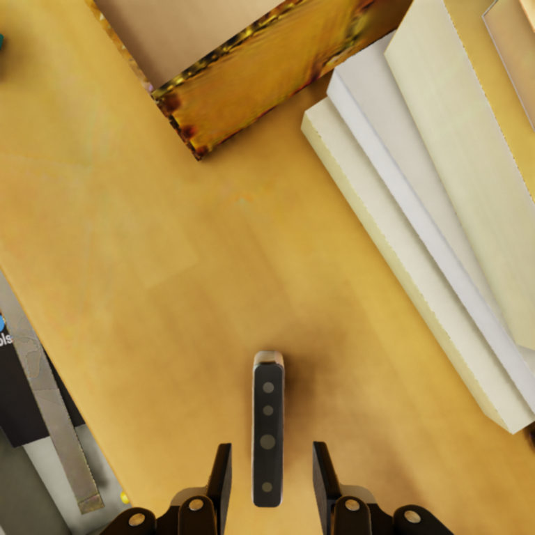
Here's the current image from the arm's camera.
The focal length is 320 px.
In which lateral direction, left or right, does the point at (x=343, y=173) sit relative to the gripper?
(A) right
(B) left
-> A
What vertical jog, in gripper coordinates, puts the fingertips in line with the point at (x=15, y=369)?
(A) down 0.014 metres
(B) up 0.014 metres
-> A
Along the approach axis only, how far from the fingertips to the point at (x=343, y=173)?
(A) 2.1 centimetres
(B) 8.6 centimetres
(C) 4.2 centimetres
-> A
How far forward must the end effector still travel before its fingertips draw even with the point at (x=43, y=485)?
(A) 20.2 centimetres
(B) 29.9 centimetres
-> A
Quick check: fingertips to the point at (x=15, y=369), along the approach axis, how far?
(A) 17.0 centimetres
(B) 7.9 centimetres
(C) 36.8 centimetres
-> A
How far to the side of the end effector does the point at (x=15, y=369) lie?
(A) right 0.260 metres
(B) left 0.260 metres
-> B
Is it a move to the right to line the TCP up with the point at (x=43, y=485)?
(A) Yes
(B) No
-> B
